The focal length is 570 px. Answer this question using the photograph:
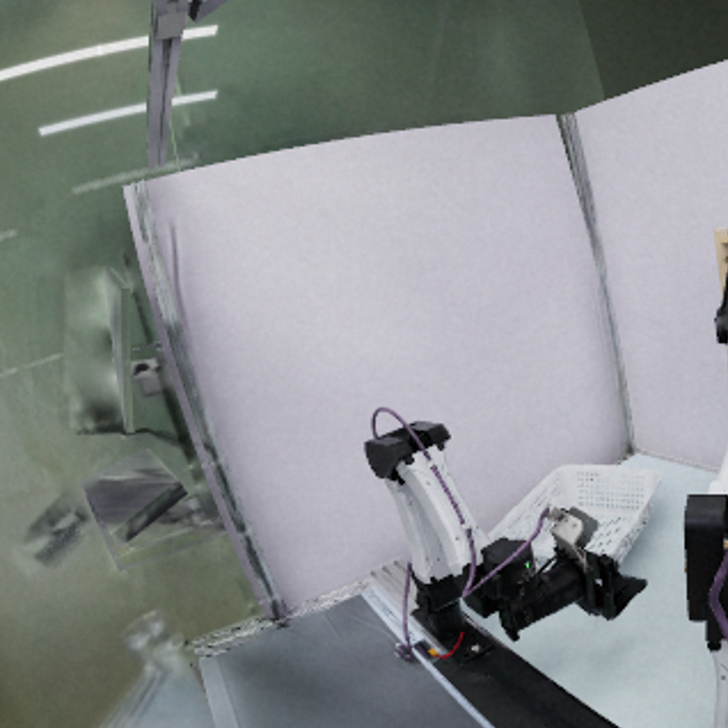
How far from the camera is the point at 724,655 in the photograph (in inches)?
13.64

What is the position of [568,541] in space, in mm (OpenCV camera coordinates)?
(248, 223, 651)

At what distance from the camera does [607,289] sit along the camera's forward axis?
1389mm

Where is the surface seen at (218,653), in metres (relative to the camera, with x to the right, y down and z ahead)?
(-0.320, 0.599, 1.070)

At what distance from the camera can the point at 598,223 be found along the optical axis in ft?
4.43

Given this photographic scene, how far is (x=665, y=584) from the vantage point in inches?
34.74

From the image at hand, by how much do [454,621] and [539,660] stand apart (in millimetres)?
168

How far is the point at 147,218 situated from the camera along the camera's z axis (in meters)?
1.00

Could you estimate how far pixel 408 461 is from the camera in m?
0.78

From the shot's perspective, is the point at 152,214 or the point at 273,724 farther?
the point at 152,214

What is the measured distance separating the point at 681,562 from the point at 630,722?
0.40m

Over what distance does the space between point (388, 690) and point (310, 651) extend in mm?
214

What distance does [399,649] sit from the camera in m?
0.95

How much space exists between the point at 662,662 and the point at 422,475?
48.4 cm

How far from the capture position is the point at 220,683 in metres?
0.97

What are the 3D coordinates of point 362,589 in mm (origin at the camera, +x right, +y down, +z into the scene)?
(-13, 496, 1198)

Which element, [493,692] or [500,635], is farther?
[500,635]

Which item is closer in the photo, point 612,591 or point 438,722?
point 612,591

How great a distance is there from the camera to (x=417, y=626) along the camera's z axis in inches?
39.79

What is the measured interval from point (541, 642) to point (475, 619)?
15.1 cm

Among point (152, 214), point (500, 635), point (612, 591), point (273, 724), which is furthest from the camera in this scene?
point (152, 214)

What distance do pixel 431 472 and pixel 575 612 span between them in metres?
0.42

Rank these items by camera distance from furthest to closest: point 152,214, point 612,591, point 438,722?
1. point 152,214
2. point 438,722
3. point 612,591
